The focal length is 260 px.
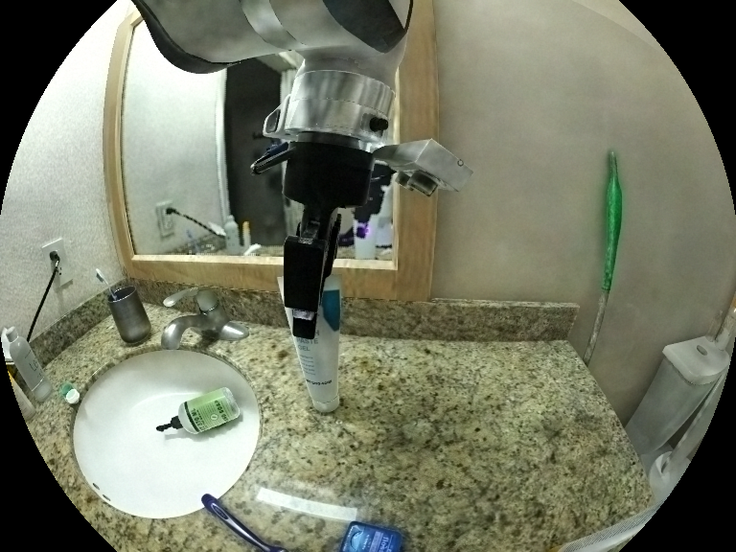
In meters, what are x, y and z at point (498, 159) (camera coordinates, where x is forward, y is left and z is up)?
(0.331, -0.200, 0.178)

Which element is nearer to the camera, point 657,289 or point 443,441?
point 443,441

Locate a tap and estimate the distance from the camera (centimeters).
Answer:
(201,324), 40.3 centimeters

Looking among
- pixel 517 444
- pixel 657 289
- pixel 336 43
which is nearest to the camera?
pixel 336 43

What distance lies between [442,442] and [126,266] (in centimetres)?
88.0

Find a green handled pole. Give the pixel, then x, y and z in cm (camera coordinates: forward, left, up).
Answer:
(613, 221), at (28.9, -42.0, 9.2)

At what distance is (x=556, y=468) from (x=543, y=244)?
34.6 cm

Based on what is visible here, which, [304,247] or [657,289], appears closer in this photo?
[304,247]

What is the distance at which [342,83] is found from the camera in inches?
5.62

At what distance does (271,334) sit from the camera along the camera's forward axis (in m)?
0.468

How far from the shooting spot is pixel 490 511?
0.536 feet

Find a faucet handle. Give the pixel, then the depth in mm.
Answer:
[208, 299], 425 mm

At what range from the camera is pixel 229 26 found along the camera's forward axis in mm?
81

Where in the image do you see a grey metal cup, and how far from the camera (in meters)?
[125, 311], 0.358 meters

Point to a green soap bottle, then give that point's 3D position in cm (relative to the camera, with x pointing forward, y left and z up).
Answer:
(217,413), at (38.0, 28.6, -26.1)

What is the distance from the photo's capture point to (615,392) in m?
0.471

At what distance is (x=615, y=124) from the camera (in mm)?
248

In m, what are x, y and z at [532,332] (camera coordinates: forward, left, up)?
(0.416, -0.316, -0.108)

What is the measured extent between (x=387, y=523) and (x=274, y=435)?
17.3 centimetres

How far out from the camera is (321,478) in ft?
0.710

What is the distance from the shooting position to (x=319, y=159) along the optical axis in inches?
6.71

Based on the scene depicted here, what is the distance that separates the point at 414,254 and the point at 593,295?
0.397 meters

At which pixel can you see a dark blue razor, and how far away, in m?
(243, 532), 0.130 m
